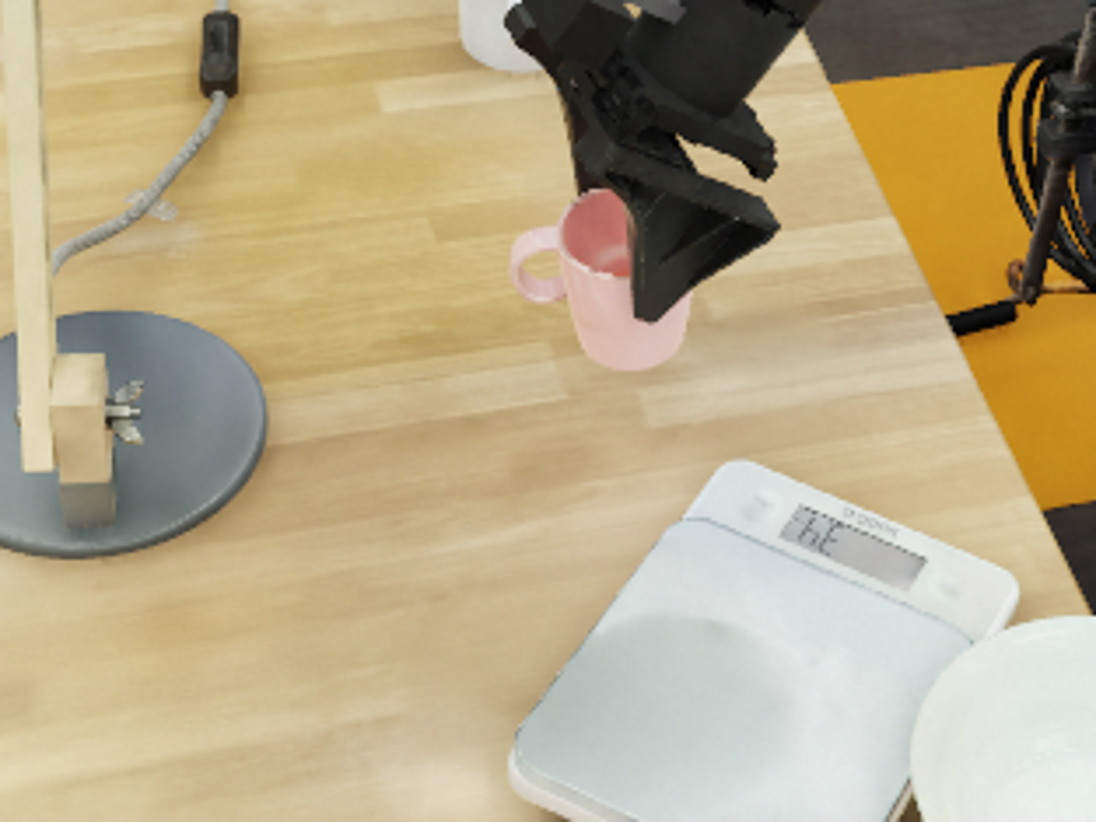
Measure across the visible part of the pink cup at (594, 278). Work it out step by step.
Real size: about 8.0 cm
Endpoints: (555, 227), (660, 363)
Size in pixels = sqrt((660 - 555)^2 + (363 - 227)^2) = 172 px
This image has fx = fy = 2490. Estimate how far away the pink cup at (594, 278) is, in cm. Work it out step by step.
Depth = focal length * real size / size in pixels = 2490 * 8.0 / 172 = 115.8 cm
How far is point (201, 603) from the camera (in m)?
1.057
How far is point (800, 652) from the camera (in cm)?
103.7
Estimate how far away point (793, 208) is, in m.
1.294
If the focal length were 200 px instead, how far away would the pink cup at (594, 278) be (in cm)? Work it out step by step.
Depth = focal length * real size / size in pixels = 200 * 8.0 / 172 = 9.3 cm
